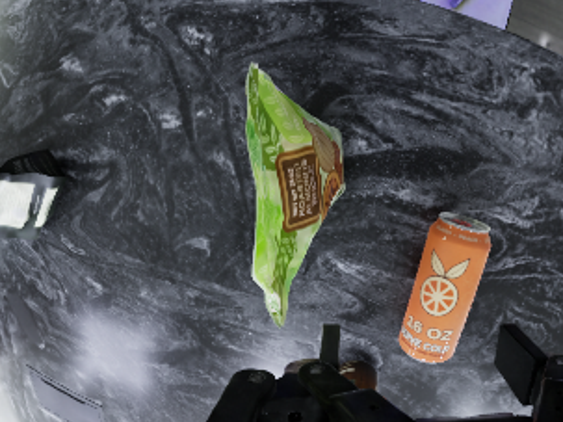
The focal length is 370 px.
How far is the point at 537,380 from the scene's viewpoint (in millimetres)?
99

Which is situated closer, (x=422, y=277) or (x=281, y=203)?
(x=281, y=203)

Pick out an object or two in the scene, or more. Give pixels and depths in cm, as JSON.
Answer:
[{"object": "orange can", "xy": [454, 272], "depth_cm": 31.6}, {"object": "black packet", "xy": [28, 196], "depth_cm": 43.8}, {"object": "green packet", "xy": [298, 171], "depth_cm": 26.8}, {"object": "table flap lid", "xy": [82, 419], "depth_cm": 63.2}]

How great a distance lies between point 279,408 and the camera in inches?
4.14

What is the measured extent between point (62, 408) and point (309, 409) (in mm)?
816

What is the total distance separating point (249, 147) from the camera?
19.4cm

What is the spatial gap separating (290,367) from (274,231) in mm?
134

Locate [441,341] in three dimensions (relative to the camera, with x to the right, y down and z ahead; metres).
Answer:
(0.162, 0.132, 0.336)

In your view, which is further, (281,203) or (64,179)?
(64,179)

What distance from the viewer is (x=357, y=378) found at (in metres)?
0.396

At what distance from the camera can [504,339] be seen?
0.130 m

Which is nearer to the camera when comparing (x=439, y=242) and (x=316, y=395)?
(x=316, y=395)

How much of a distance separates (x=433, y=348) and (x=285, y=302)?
18.9 cm

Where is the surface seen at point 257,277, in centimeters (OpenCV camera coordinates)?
(-1.5, 3.9, 21.5)

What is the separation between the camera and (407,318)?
363 mm

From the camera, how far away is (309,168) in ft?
0.925

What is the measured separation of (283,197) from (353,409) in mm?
187

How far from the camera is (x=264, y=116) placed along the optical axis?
0.237 m
